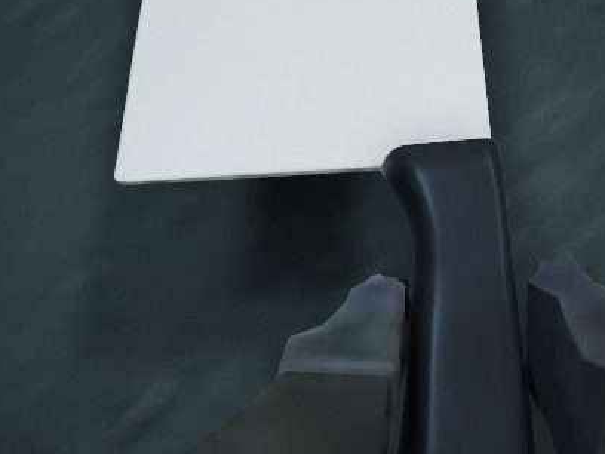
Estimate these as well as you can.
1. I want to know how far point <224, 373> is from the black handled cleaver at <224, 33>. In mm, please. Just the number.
63
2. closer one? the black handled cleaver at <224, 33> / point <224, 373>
black handled cleaver at <224, 33>
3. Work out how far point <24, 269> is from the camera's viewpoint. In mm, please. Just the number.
146
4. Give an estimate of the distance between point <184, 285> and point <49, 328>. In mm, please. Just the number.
25
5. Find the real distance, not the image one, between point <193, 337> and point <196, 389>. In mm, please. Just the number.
9
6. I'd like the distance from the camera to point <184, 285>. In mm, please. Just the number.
144
